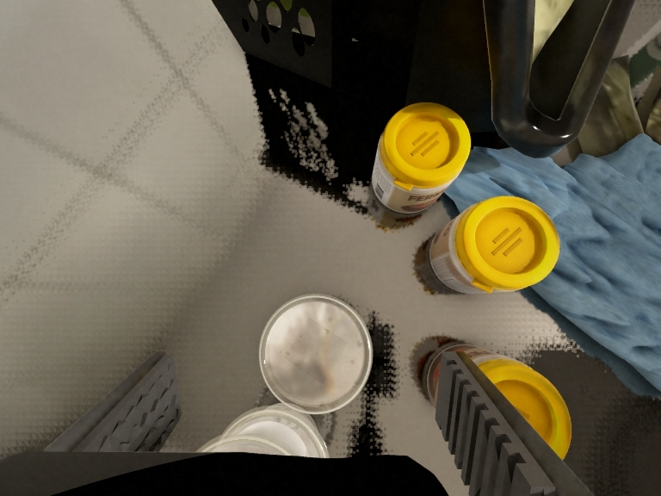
How far from the jar seen at (443, 247) is the spot at (503, 109) (centimetres)?
8.6 cm

How much distance separates the camera from the jar seen at (443, 247) (centimetres)?
18.3 cm

Please report the distance between the lens and the spot at (503, 109). (in centimetres)
15.9 cm

Depth reading at the spot at (640, 144) (centimetres)?
20.5 cm

Looking at this photo, is the spot at (136, 352) or the spot at (318, 9) farther from where the picture was taken?
the spot at (136, 352)

Check whether the distance from the camera to the spot at (591, 393) exceeds 40 cm.
no

